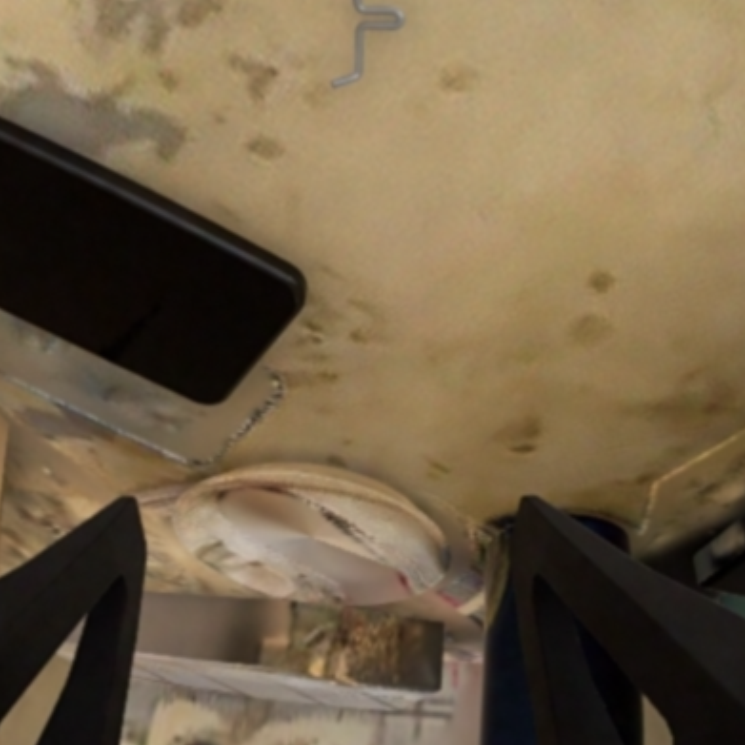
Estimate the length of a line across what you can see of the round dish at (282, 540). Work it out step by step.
Real size ≈ 14.0 cm
Edge pixels: (173, 508), (451, 558)
Size in the image = √((451 - 173)² + (558 - 508)²) = 282 px
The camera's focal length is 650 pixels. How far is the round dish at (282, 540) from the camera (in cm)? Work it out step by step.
Depth = focal length × real size / size in the image = 650 × 14.0 / 282 = 32.3 cm
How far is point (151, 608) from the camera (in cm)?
43.3
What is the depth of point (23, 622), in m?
0.069
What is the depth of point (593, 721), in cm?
9.0
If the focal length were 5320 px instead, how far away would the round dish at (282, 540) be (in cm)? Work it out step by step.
Depth = focal length × real size / size in the image = 5320 × 14.0 / 282 = 264.1 cm
